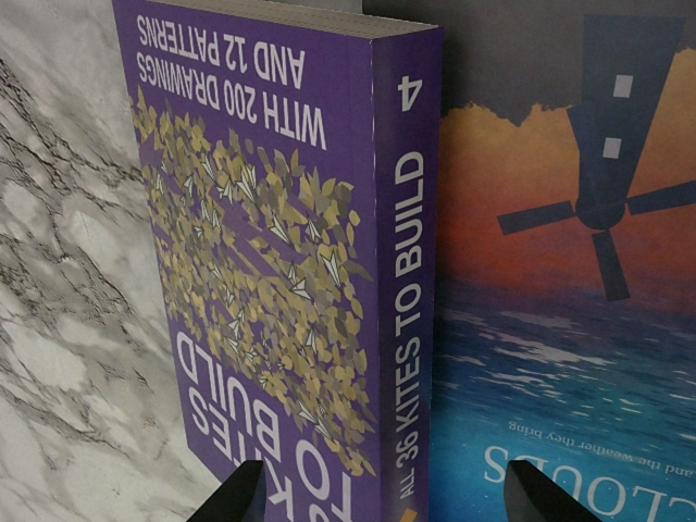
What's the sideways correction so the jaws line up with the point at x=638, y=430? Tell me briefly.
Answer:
70 millimeters right, roughly.
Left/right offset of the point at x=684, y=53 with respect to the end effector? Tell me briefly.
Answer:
Best guess: 59 millimeters right.
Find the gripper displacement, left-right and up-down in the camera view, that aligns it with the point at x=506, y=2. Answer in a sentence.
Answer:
You'd go 26 millimeters right and 86 millimeters up.
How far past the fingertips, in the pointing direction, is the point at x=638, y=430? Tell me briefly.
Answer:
31 millimeters in the pointing direction.
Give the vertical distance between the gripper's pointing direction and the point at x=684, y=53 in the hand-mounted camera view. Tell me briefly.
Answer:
78 millimeters up in the tool frame.
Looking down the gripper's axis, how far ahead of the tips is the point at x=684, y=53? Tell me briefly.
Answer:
Roughly 34 millimeters ahead of the tips.
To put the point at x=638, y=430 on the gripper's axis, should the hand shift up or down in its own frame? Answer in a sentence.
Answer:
The gripper should go down.
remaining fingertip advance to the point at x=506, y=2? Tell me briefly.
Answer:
49 millimeters ahead.
